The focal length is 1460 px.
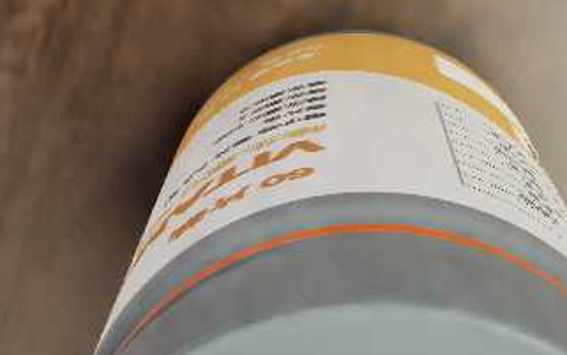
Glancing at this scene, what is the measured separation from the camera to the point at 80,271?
0.211m

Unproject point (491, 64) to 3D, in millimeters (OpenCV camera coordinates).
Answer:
(29, -16, 202)

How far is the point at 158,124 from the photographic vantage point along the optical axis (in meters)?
0.205

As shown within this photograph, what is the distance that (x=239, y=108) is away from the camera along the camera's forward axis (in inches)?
6.65

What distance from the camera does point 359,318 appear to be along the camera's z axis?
9.7cm

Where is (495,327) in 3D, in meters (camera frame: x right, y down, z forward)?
(0.014, 0.010, 0.097)

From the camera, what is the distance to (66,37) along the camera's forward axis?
0.664 feet

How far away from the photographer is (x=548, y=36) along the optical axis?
0.657 feet

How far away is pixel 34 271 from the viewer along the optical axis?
0.211m

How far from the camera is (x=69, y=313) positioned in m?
0.213

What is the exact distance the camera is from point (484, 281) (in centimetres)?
10.5
